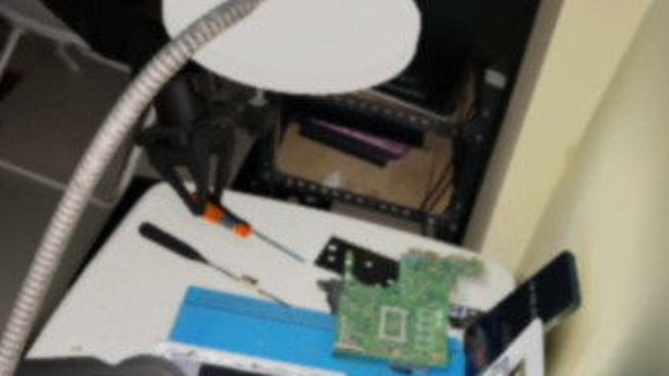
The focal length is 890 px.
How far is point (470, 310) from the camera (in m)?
0.978
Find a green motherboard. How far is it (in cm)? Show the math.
Pixel: (401, 331)
Endpoints: (338, 300), (447, 316)
Apparent span = √((447 - 338)² + (316 - 300)²) = 110 px
Physical span ≈ 11.7 cm
Distance from the camera = focal length · physical span / apparent span = 890 · 11.7 / 110 = 94.7 cm
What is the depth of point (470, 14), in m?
1.919
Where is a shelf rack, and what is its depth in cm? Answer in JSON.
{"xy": [493, 73], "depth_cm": 159.7}
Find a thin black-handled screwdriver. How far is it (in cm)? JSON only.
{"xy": [163, 241], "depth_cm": 98.1}
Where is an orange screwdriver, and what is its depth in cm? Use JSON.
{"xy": [216, 216], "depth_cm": 94.1}
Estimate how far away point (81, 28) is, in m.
0.910
